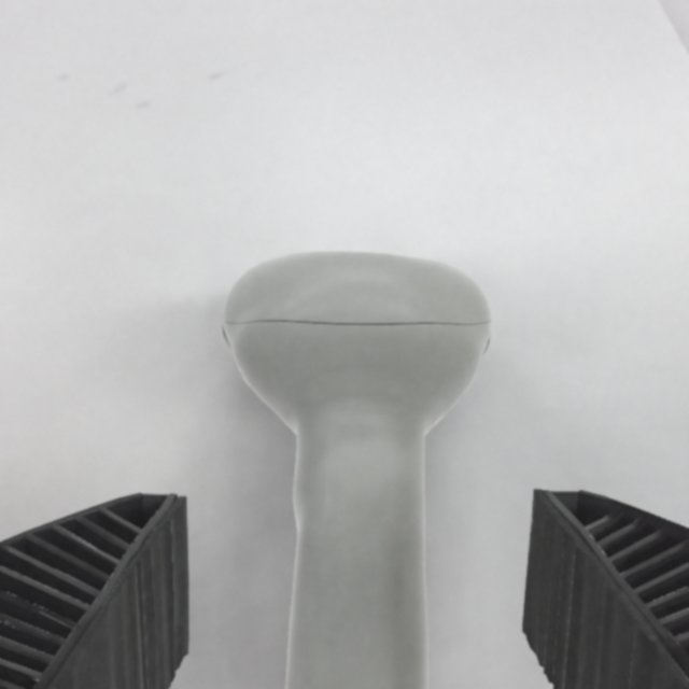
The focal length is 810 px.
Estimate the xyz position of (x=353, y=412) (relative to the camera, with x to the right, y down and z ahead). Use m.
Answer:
(0.002, 0.015, 0.171)

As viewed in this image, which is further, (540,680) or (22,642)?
(540,680)

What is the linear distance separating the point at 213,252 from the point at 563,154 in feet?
0.43

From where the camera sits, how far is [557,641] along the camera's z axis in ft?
0.38

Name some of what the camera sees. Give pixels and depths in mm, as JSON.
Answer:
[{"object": "light grey scanner", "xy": [334, 360], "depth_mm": 164}]

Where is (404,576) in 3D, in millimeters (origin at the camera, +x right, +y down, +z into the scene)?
(12, 47, 165)

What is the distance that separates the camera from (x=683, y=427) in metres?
0.24

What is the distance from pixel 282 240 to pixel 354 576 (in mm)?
140

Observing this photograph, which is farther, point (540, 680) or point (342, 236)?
point (342, 236)

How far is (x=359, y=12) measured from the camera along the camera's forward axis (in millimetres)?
324

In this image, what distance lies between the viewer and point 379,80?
30.7cm

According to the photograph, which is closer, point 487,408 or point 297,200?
point 487,408

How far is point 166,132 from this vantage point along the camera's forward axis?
0.29m

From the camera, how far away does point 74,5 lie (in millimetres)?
325

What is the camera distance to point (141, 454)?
0.778 ft

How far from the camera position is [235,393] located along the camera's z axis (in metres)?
0.25

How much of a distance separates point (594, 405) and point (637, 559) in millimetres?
142

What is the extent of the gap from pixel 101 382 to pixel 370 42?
17.0 cm
